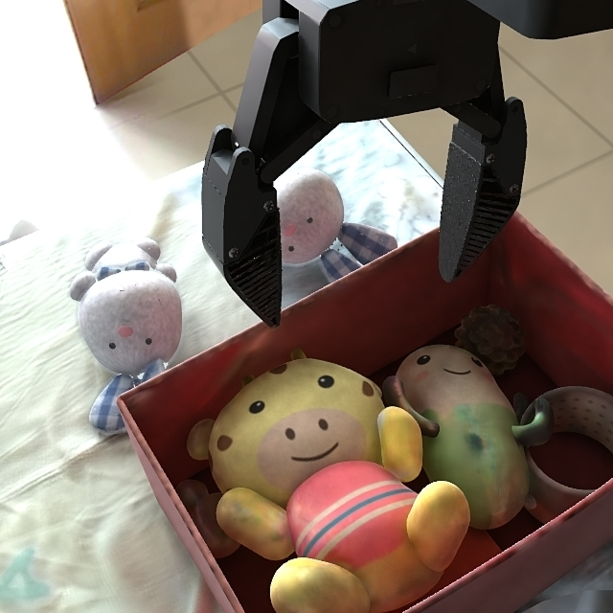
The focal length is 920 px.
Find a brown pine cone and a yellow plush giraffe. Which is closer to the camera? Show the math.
Brown pine cone: at (501, 344), depth ≈ 64.1 cm
Yellow plush giraffe: at (288, 489), depth ≈ 53.1 cm
Comparison: 53.1 < 64.1
Closer to the camera: yellow plush giraffe
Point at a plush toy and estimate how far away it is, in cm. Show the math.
Pixel: (128, 283)
Endpoints: (80, 341), (185, 323)
Size in the image = sqrt((185 - 80)^2 + (341 - 323)^2) = 107 px
Actual size ≈ 7.8 cm
Depth = focal length * actual size / size in the image = 920 * 7.8 / 107 = 67.1 cm
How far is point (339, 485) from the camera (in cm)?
52.1
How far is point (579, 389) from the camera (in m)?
0.600
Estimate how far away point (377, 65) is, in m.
0.349
